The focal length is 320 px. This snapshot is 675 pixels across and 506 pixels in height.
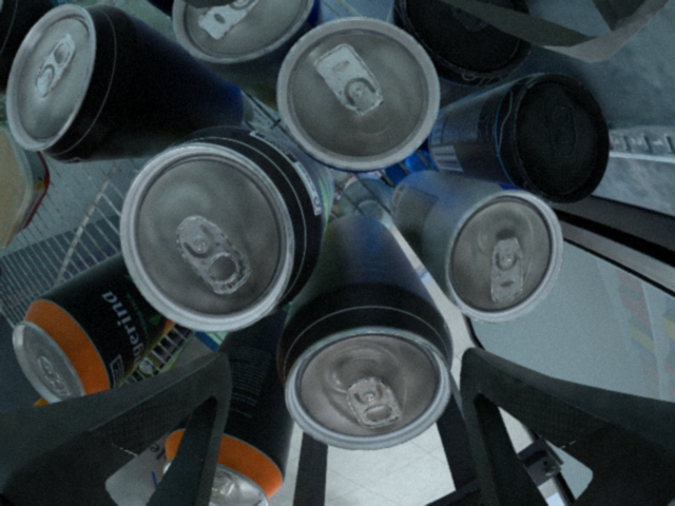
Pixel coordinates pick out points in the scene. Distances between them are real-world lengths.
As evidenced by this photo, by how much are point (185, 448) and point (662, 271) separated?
0.251m

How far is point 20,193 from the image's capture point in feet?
0.624

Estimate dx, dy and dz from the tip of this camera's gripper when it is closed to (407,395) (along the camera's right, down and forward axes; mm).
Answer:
(20, 11, 4)

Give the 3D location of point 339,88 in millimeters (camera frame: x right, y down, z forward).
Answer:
(0, -51, 90)

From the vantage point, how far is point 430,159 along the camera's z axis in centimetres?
32.9

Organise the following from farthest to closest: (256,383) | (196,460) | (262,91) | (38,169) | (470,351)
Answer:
(38,169), (256,383), (262,91), (470,351), (196,460)

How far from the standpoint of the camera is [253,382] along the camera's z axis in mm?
160

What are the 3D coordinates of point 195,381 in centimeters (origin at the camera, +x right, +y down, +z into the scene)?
(-3.4, 3.1, 6.7)

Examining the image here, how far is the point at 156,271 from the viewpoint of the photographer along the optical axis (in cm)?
8.6

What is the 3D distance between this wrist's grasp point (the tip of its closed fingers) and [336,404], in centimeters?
1.6

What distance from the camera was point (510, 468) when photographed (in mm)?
62

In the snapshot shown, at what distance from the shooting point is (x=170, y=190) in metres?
0.079

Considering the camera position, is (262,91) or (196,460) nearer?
(196,460)

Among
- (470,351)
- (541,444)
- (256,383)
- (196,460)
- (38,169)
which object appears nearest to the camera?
(196,460)

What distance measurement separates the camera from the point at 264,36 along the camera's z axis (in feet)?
0.281

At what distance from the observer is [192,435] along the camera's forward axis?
7.1 cm

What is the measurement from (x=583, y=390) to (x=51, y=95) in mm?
170

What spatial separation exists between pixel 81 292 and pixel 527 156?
8.20 inches

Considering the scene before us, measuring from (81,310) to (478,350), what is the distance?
0.164 metres

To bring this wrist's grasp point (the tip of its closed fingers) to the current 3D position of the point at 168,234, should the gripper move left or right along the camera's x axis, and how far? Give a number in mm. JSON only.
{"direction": "left", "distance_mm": 51}

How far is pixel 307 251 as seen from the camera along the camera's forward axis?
0.092 meters

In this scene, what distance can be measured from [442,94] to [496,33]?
0.039 meters

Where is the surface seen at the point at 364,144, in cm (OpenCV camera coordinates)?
(0.8, -3.4, 9.7)

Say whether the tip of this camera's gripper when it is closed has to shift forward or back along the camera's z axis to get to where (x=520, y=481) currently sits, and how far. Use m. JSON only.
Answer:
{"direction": "back", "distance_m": 0.034}

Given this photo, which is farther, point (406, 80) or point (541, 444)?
point (541, 444)

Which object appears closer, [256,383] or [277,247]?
[277,247]
